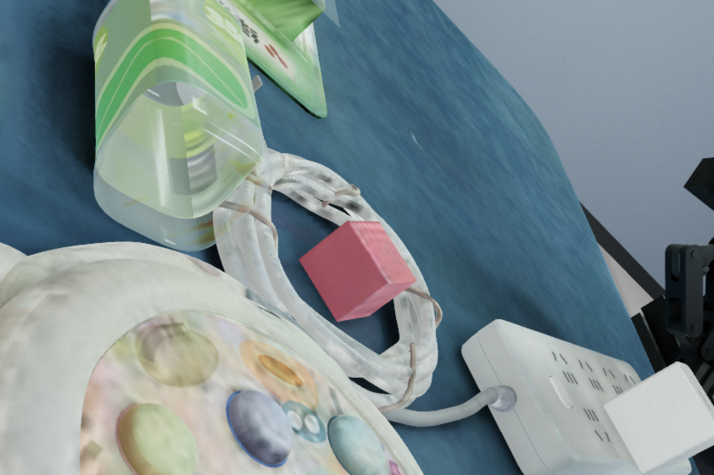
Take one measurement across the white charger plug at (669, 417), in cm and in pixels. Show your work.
Actual size ≈ 5.6 cm
Edge pixels: (624, 443), (707, 396)
Size in the image = √((707 - 624)² + (443 - 396)²) = 95 px
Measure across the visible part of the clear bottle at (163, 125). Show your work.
Actual size ≈ 6.3 cm
Edge pixels: (95, 126), (260, 125)
Size in the image = √((260 - 95)² + (126 - 125)²) = 165 px
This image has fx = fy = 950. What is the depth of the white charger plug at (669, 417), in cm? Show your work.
Depth = focal length × actual size / size in the image = 950 × 5.6 / 95 = 56.0 cm
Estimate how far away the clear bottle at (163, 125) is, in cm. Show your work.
Depth = focal length × actual size / size in the image = 950 × 6.3 / 165 = 36.3 cm
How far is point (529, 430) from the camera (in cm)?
50.6
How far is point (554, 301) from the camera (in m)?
0.76
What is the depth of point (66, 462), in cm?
20.2
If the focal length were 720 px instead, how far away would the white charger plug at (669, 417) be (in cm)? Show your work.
Depth = focal length × actual size / size in the image = 720 × 5.6 / 95 = 42.4 cm
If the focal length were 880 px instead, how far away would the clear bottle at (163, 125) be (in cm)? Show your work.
Depth = focal length × actual size / size in the image = 880 × 6.3 / 165 = 33.6 cm
